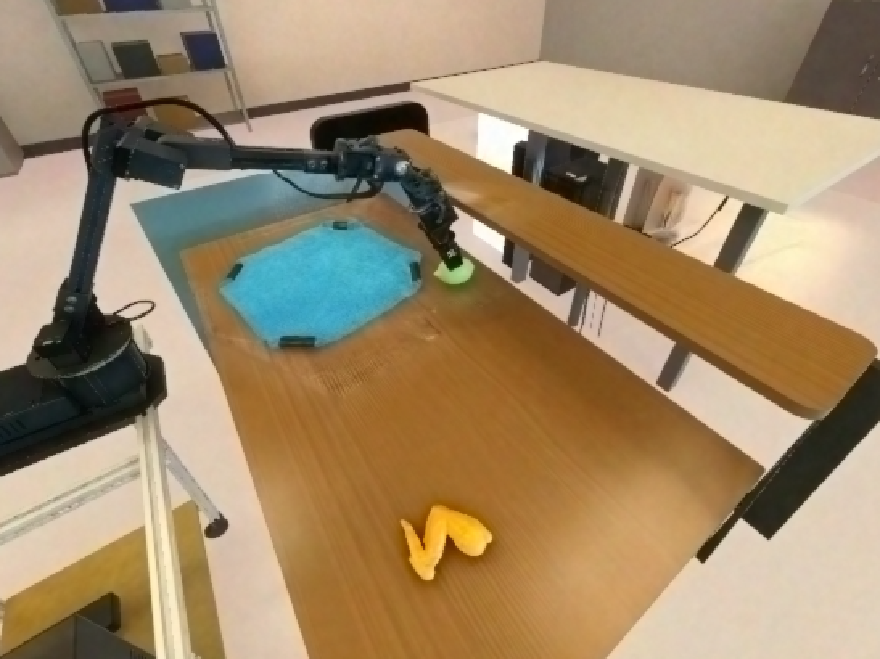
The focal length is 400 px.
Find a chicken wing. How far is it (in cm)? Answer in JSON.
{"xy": [470, 536], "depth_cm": 33.8}
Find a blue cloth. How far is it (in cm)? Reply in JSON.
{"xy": [337, 294], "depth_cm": 62.8}
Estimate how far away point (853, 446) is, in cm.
35.0
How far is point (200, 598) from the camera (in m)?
0.773
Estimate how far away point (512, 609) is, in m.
0.315
